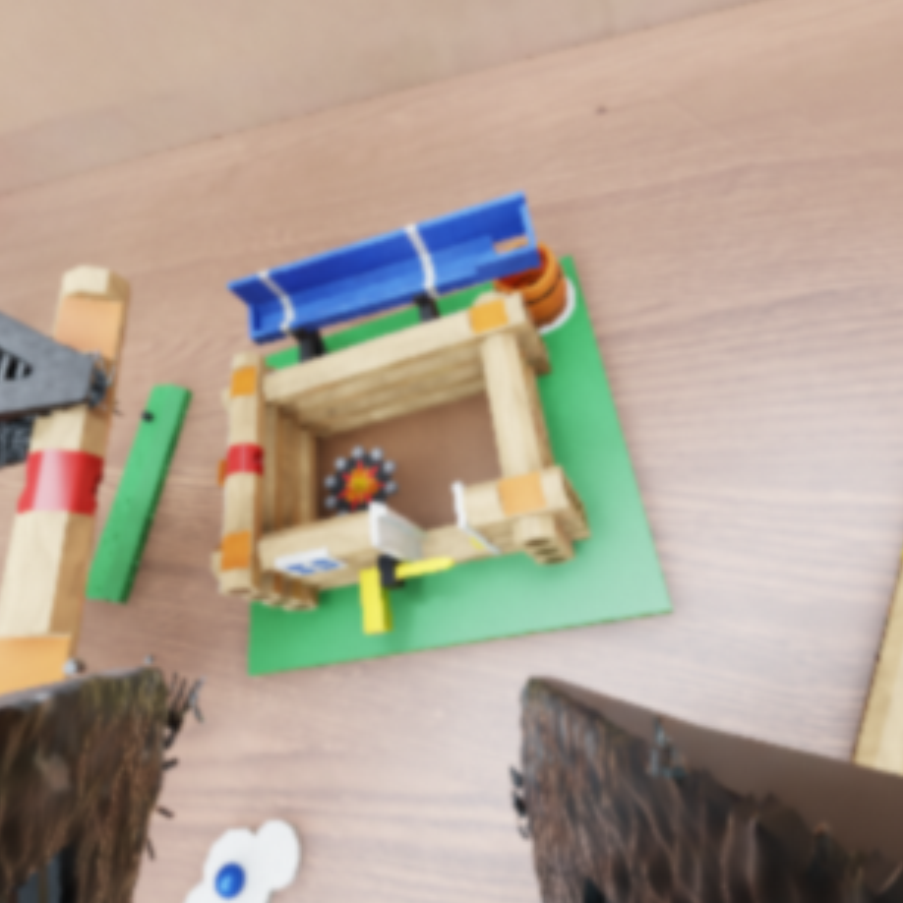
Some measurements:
> What's the biggest dimension of the gutter located at x=458, y=237 (meters)? Digits only.
0.187
> Tell me the width of the gutter located at x=458, y=237 in the real world. Give it in meters. Digits only.
0.043
> camera to the log located at x=33, y=571 distance pls
Give it in meters. Digits only.
0.172
> Camera distance of the cloud located at x=270, y=863 (meters)? Digits only.
0.341
